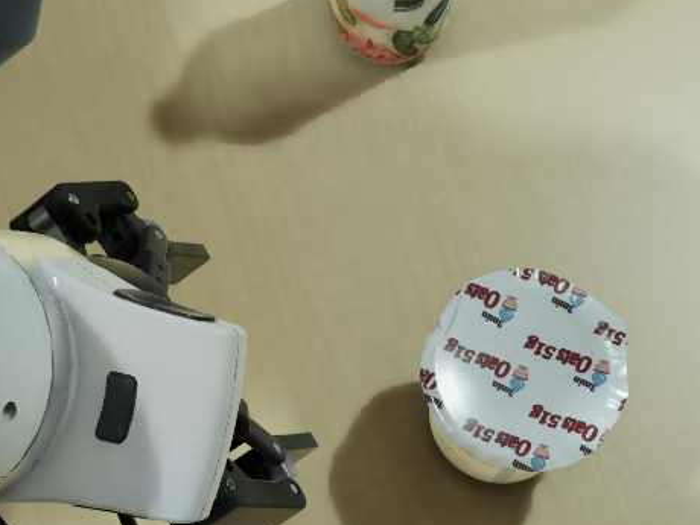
[request] Would you say the point at (22, 136) lies more than 210 cm from where the camera is?
[reply] no
[request] Is the point at (31, 452) set back farther from the camera than the point at (422, 312)?
[reply] no
[request] Could you tell me how far apart the bottle near (410, 11) and the point at (315, 391) really are (cm)? Use a full sentence.
[reply] A string stretched from the bottle near (410, 11) to the point at (315, 391) would measure 20.0 cm.
[request] Camera-to-bottle near (410, 11) range (cm)? Use a full sentence.
[reply] In this image, the depth of the bottle near (410, 11) is roughly 95.1 cm.
[request] How far off is the point at (591, 481) from whoever took this picture (cm)? Tell me briefly.
[reply] The camera depth at the point at (591, 481) is 94.2 cm.
